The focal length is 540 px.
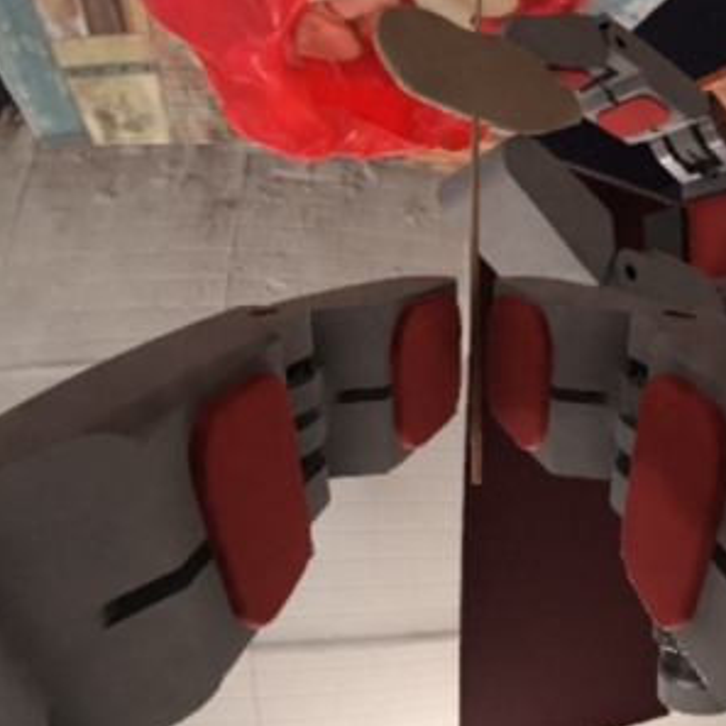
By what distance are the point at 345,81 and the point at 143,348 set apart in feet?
1.419

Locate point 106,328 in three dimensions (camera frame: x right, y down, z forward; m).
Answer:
(-0.702, -0.126, 1.384)

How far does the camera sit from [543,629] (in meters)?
1.466

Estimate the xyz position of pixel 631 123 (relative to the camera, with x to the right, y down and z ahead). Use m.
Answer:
(0.105, -0.111, 0.201)

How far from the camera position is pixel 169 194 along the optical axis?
4.818 ft

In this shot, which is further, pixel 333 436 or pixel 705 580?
pixel 333 436

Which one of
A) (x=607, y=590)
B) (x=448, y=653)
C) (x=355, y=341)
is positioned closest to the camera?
(x=355, y=341)

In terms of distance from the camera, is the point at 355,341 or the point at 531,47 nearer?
the point at 355,341

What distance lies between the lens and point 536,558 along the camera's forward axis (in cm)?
150.1

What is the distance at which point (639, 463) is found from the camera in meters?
0.063

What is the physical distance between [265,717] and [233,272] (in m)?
1.212

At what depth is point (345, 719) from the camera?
1.302 meters

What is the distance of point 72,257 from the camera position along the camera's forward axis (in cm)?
139.5

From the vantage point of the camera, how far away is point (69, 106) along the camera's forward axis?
49.5cm

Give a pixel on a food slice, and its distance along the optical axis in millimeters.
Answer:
(529, 94), 147 millimeters

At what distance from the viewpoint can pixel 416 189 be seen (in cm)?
160.0

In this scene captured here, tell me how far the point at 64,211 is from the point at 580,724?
2.320 m
